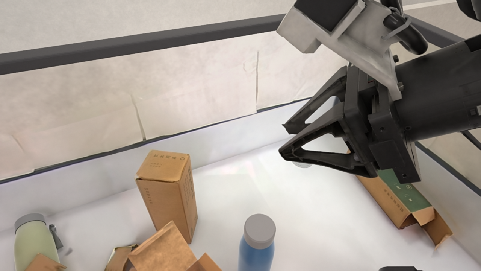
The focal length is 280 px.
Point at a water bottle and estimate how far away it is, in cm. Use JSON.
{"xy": [263, 244], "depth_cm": 37.0}
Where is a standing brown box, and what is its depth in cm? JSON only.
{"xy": [168, 186], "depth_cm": 43.1}
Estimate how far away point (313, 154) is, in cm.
23.8
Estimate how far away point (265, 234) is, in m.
0.372
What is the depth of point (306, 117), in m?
0.259
